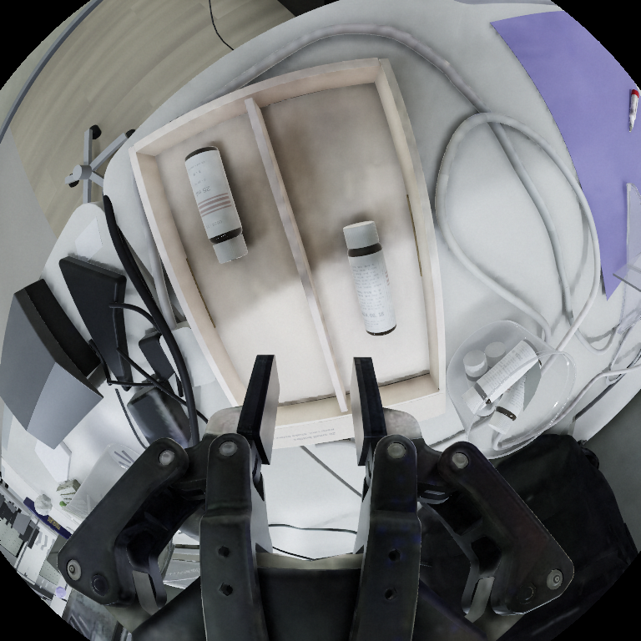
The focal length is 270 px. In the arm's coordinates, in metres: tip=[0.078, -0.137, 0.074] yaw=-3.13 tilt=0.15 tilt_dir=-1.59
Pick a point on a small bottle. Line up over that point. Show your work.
Small bottle: at (367, 291)
Going straight down, the gripper lands at: (316, 304)
Offset right in the picture ≈ 0.033 m
Offset up in the picture ≈ 0.009 m
Picture right, in the arm's axes = (cos(yaw), sin(yaw)) = (cos(-3.13), sin(-3.13)) = (-1.000, -0.012)
Picture up, in the arm's axes = (-sin(yaw), cos(yaw)) = (0.012, -1.000)
Move = offset right × picture right + offset up × picture up = 0.033 × (-1.000, -0.012) + 0.009 × (0.012, -1.000) = (-0.033, -0.009) m
Goal = tip + move = (0.078, -0.137) + (-0.033, -0.009) = (0.045, -0.146) m
Distance to move = √((-0.033)² + (-0.009)²) = 0.034 m
Lined up before moving (within 0.02 m)? 0.034 ≥ 0.02, so no
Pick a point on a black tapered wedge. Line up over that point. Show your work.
Black tapered wedge: at (93, 298)
Going straight down, the gripper lands at: (316, 304)
Offset right in the picture ≈ -0.201 m
Offset up in the picture ≈ 0.005 m
Picture right, in the arm's axes = (cos(yaw), sin(yaw)) = (cos(-3.13), sin(-3.13)) = (-1.000, -0.012)
Picture up, in the arm's axes = (-sin(yaw), cos(yaw)) = (0.012, -1.000)
Move = offset right × picture right + offset up × picture up = -0.201 × (-1.000, -0.012) + 0.005 × (0.012, -1.000) = (0.201, -0.003) m
Goal = tip + move = (0.078, -0.137) + (0.201, -0.003) = (0.279, -0.140) m
Distance to move = √(0.201² + (-0.003)²) = 0.201 m
Lined up before moving (within 0.02 m)? 0.201 ≥ 0.02, so no
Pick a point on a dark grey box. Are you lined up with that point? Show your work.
Dark grey box: at (47, 388)
Going straight down, the gripper lands at: (316, 304)
Offset right in the picture ≈ -0.302 m
Offset up in the picture ≈ -0.084 m
Picture right, in the arm's axes = (cos(yaw), sin(yaw)) = (cos(-3.13), sin(-3.13)) = (-1.000, -0.012)
Picture up, in the arm's axes = (-sin(yaw), cos(yaw)) = (0.012, -1.000)
Move = offset right × picture right + offset up × picture up = -0.302 × (-1.000, -0.012) + (-0.084) × (0.012, -1.000) = (0.301, 0.088) m
Goal = tip + move = (0.078, -0.137) + (0.301, 0.088) = (0.379, -0.049) m
Distance to move = √(0.301² + 0.088²) = 0.314 m
Lined up (within 0.02 m)? 0.314 ≥ 0.02, so no
